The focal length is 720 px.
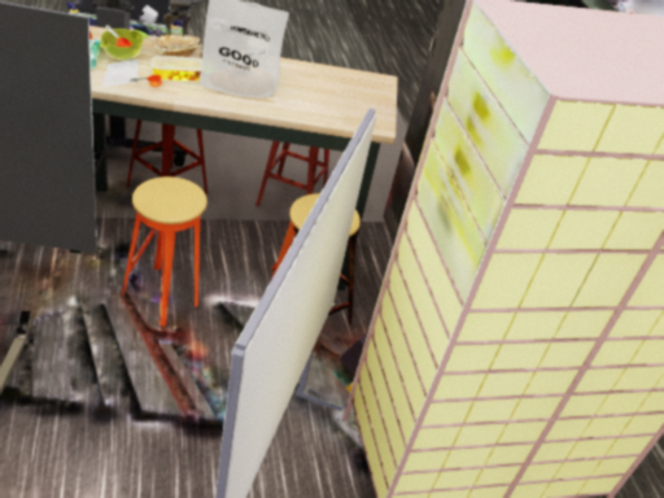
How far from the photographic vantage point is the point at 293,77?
346.1cm

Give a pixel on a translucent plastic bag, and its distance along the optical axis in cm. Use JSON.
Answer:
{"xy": [234, 43], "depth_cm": 311.0}

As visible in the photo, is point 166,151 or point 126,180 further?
point 126,180

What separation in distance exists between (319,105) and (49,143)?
4.440ft

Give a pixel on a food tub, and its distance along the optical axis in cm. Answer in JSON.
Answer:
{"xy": [183, 71], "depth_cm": 321.6}

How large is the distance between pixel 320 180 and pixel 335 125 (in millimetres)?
1353

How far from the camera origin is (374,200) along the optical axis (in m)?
4.476

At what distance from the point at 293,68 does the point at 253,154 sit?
1173 millimetres

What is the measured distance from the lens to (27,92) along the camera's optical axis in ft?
7.100

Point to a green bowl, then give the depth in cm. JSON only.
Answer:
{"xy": [132, 52], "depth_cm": 325.6}

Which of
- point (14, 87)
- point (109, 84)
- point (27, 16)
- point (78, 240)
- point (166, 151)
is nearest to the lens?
point (27, 16)

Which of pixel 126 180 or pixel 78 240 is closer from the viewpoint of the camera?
pixel 78 240

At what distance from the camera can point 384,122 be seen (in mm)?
3282

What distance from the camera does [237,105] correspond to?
10.423 feet

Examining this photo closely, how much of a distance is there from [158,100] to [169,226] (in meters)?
0.547

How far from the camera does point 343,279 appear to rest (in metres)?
3.510

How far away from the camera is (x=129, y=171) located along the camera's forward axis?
13.409 ft

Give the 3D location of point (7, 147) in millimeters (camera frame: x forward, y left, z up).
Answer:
(2290, 1027, 322)

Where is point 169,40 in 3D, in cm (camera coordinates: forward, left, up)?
(342.0, 76.8, 98.2)

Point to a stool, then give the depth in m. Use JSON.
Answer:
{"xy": [153, 197], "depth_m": 3.086}

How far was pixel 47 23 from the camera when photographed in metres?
2.024
